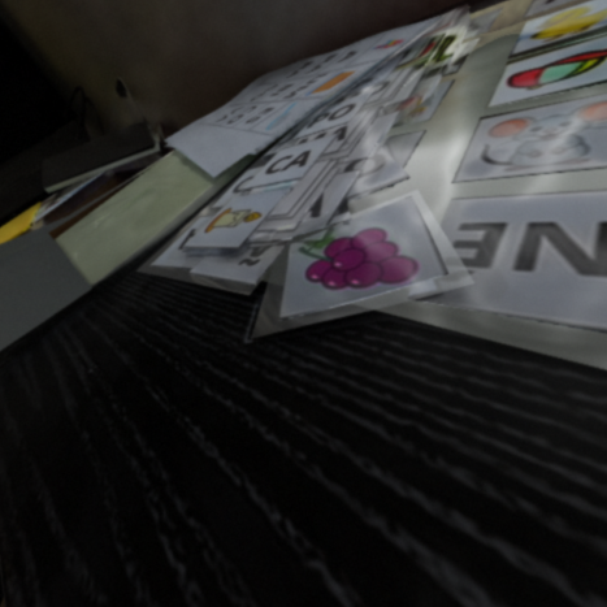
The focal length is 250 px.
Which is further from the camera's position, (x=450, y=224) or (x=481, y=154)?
(x=481, y=154)

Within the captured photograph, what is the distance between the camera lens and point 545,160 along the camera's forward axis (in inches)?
3.79

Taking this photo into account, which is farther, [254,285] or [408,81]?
[408,81]

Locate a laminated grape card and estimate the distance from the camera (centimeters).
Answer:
(420, 256), 8.0 centimeters

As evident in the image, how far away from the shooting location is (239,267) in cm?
11.4

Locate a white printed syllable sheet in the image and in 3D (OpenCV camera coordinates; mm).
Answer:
(328, 74), at (21, -201, 278)

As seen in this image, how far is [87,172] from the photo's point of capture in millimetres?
549

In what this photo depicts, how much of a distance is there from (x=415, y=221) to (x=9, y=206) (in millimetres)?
1050

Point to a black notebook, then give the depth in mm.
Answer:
[70, 167], 592 mm

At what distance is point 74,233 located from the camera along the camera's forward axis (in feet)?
0.918

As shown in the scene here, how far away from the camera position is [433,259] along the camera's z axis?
3.05 inches

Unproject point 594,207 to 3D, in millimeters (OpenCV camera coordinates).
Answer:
(77, -23, 75)

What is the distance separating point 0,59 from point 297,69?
942 millimetres

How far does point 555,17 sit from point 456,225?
189 mm

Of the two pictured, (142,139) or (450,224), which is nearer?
(450,224)

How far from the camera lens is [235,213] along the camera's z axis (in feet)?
0.494

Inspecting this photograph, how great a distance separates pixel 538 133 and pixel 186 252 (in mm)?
163

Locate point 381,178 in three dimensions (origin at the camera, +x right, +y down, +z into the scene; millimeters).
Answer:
(32, -48, 118)

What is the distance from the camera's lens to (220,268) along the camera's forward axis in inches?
4.72

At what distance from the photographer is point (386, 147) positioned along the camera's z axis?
14.8 cm
